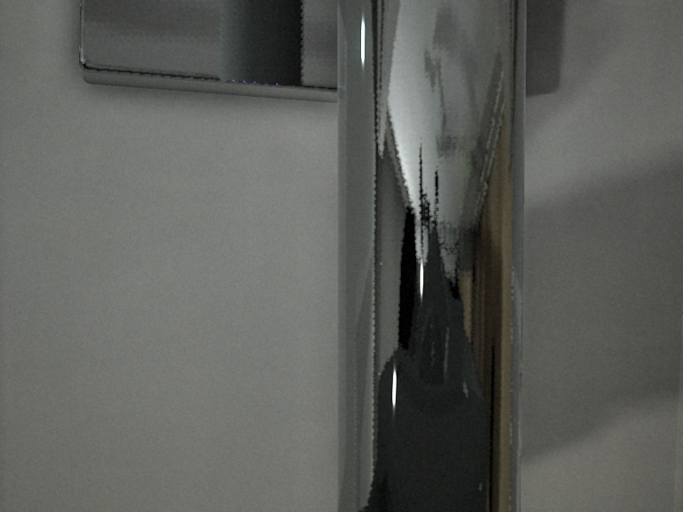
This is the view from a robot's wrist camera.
What's the range from the camera to the spot at (x=590, y=349)?
A) 143 mm
B) 67 mm

A

depth of the spot at (x=589, y=402)
A) 84 mm
B) 49 mm
C) 144 mm
D) 246 mm

C

What's the distance to the spot at (x=215, y=264) from the camera position?
A) 177 mm
B) 258 mm
C) 121 mm

C

What's the camera's distance to the spot at (x=234, y=29)?
A) 237 mm
B) 110 mm

B

How far off is the spot at (x=671, y=192) from whoever took this picture?
A) 316 mm
B) 682 mm
C) 147 mm
D) 68 mm

C

Where along the depth axis is the spot at (x=340, y=451), counting from the camera?
A) 111 mm
B) 178 mm
C) 69 mm
D) 285 mm

C

